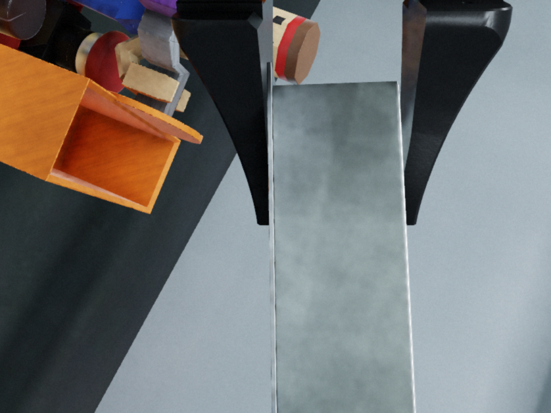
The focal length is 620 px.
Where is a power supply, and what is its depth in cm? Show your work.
Position in the image: (320, 249)
Opposite edges: (269, 283), (409, 281)
Size in pixels = √((409 - 269)² + (283 - 281)²) = 140 px
Physical size ≈ 3.9 cm
Depth = focal length · physical size / size in pixels = 620 · 3.9 / 140 = 17.3 cm
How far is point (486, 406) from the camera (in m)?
0.78
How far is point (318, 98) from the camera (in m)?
0.18
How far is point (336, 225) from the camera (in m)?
0.17
